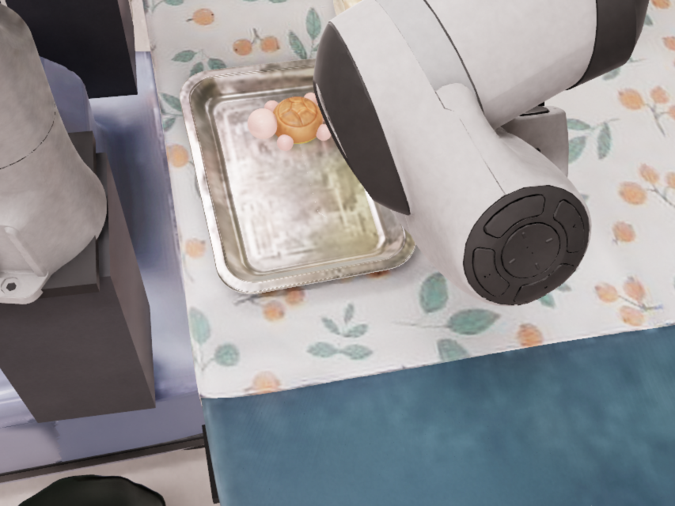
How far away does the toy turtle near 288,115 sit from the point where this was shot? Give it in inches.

34.3 inches.

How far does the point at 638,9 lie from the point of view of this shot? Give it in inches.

17.7 inches.

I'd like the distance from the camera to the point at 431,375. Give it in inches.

30.5 inches.

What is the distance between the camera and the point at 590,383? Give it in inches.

30.6 inches.

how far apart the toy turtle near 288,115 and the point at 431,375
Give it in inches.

11.4 inches.

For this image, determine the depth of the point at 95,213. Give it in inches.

31.8 inches.

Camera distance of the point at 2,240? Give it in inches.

29.1 inches.

